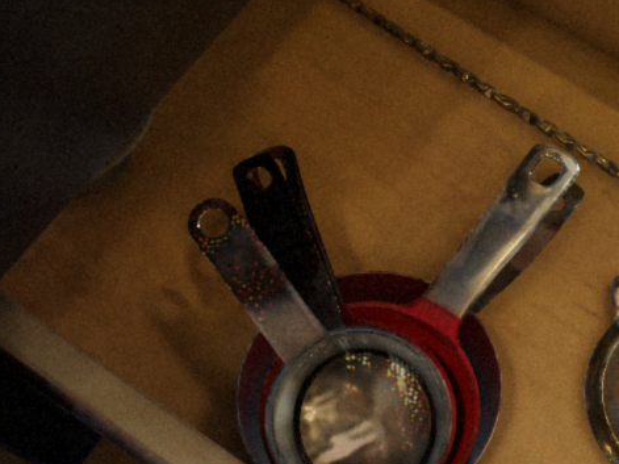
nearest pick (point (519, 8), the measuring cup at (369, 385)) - the measuring cup at (369, 385)
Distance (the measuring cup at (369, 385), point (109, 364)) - 4 in
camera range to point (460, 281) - 12 in
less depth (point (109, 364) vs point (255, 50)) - point (109, 364)
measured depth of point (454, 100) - 16 in
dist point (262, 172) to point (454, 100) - 4 in
